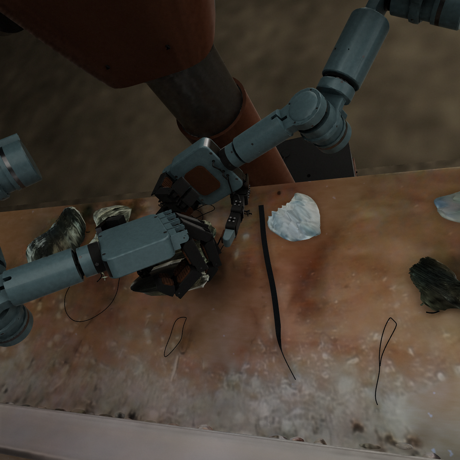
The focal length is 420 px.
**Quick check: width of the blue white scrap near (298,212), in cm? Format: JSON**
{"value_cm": 8.7}

